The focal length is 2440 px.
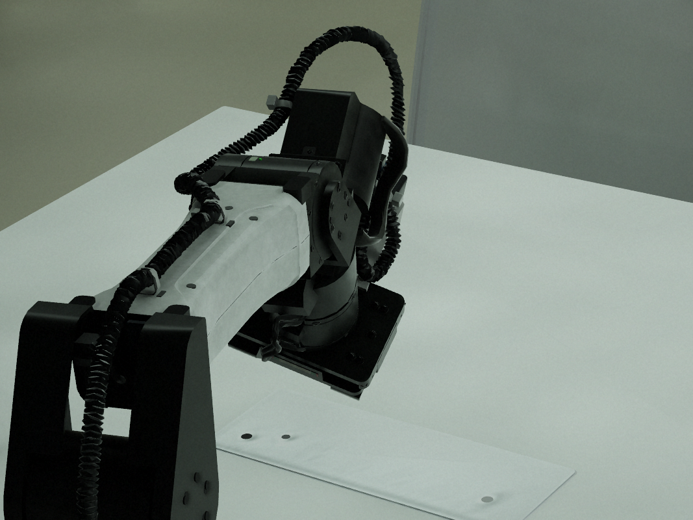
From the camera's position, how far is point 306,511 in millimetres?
1933

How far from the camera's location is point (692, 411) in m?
2.040

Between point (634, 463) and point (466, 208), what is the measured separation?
1.735 feet

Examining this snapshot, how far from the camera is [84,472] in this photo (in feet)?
3.739

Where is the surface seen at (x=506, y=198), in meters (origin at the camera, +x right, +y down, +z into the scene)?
(0.162, -0.062, 2.454)

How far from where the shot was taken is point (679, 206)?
2411 mm

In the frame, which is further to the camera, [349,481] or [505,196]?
[505,196]

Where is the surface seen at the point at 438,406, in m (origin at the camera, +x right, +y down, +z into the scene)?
(0.079, 0.125, 2.074)

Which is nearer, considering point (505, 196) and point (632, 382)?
point (632, 382)

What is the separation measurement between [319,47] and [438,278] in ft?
2.657

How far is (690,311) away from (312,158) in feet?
2.709

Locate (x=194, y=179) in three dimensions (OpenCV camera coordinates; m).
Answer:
(-0.085, -0.045, 1.355)

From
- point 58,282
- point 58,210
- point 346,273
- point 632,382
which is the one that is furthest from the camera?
point 58,210

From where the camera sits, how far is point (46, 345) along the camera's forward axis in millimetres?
1205

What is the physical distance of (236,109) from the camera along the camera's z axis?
2.718 m

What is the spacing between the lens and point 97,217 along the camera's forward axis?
97.45 inches

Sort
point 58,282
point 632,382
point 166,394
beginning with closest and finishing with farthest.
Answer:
point 166,394
point 632,382
point 58,282

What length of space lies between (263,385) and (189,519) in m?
0.925

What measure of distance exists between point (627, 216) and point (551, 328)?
9.76 inches

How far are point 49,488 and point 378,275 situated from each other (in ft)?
1.284

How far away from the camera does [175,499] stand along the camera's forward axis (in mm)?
1184

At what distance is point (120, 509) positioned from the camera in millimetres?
1190

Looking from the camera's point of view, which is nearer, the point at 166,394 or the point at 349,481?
the point at 166,394
